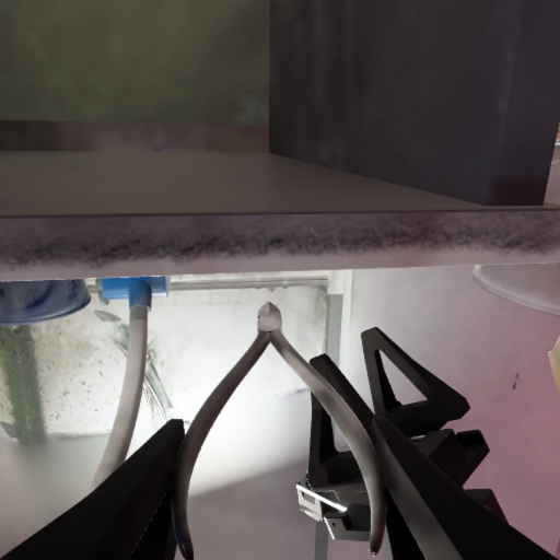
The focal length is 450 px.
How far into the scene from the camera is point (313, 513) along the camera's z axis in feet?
1.099

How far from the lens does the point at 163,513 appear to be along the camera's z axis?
92 mm

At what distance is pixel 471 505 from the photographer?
6.7 cm

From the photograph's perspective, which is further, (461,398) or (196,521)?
(196,521)

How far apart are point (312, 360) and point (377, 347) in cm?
5.8

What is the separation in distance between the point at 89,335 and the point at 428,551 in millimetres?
421

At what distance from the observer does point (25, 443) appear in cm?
45.8

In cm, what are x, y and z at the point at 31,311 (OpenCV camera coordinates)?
(-17.8, 2.2, 31.8)

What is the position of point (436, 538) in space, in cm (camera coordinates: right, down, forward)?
(2.3, 3.7, 6.4)

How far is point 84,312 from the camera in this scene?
1.397ft

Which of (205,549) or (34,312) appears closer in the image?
(34,312)

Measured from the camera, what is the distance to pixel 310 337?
473 mm

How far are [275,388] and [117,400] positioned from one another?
16.4 cm

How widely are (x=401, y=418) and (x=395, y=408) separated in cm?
1.1

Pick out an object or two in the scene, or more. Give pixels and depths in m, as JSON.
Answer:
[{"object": "metal nippers", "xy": [353, 427], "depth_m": 0.107}]

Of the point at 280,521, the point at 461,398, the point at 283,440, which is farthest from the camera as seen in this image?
the point at 280,521

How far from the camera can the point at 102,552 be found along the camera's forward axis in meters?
0.060

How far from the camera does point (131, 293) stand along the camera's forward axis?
22.4 cm
